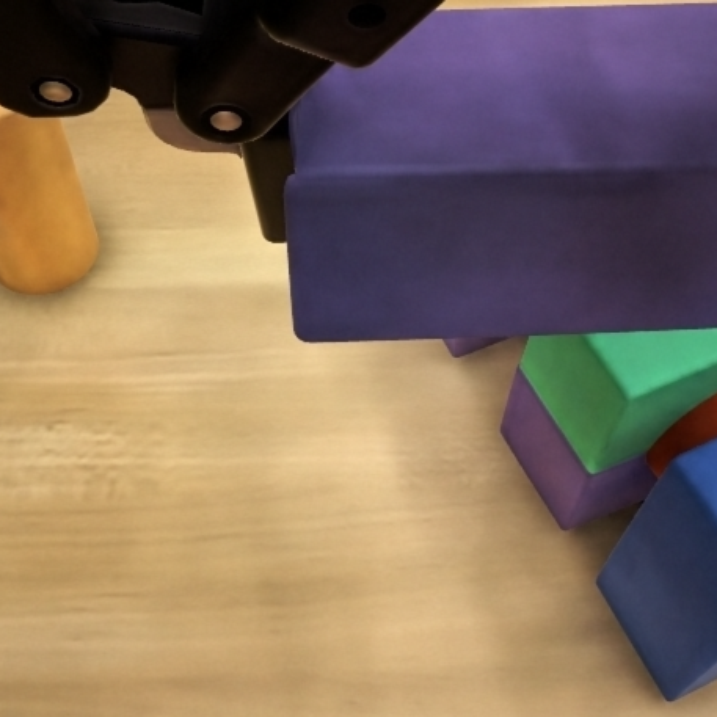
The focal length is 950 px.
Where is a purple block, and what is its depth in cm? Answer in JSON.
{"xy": [636, 206], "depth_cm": 13.7}
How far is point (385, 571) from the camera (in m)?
0.271
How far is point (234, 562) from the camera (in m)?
0.272
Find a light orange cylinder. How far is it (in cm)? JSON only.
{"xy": [19, 160], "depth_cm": 27.4}
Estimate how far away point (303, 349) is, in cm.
31.2
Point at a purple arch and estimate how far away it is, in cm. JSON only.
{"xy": [540, 432], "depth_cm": 26.5}
